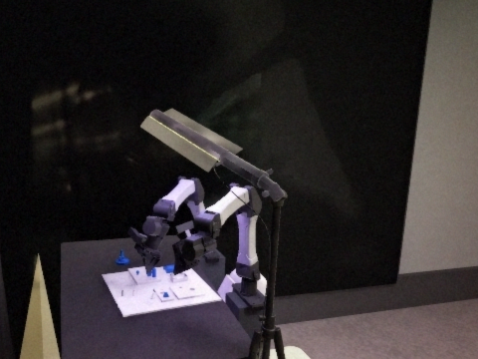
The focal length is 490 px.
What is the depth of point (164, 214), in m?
1.897
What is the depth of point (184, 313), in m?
1.779
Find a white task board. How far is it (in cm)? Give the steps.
Pixel: (189, 286)
Edge pixels: (111, 295), (202, 280)
Size in the image = √((202 - 111)² + (295 - 280)²) = 92 px
Real size ≈ 37.9 cm
Depth = focal length · real size / size in the image = 490 · 37.9 / 92 = 201.9 cm
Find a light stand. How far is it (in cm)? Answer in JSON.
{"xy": [177, 136], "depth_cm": 158.5}
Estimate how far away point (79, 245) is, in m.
2.422
